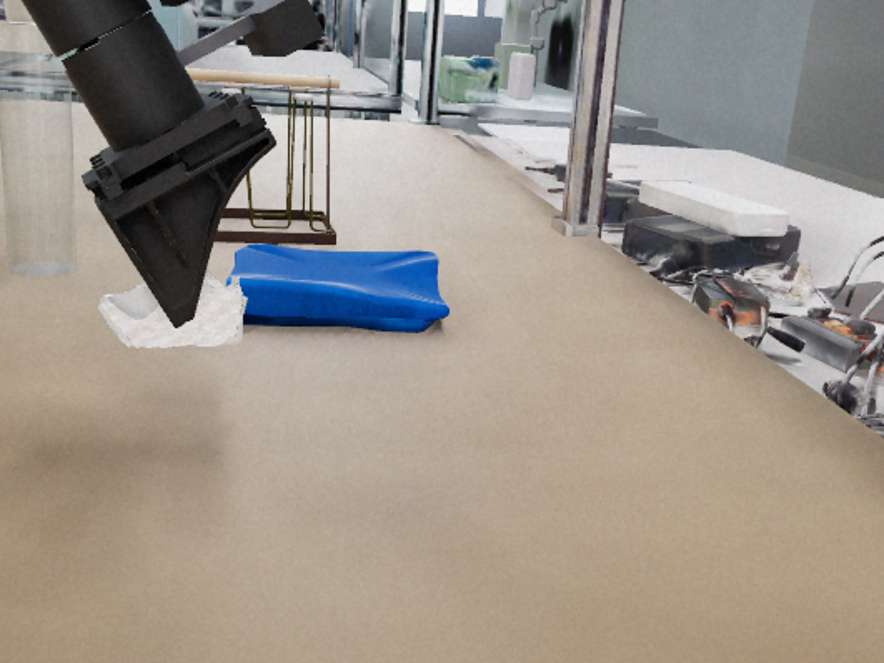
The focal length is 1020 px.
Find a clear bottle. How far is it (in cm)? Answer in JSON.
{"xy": [47, 244], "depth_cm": 89.5}
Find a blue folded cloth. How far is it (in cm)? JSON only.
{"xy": [300, 295], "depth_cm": 81.8}
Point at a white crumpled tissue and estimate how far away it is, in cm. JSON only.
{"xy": [140, 307], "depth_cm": 58.1}
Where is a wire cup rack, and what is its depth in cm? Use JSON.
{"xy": [272, 79], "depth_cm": 112.1}
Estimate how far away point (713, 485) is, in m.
0.604
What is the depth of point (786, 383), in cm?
79.3
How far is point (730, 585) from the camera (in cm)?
49.5
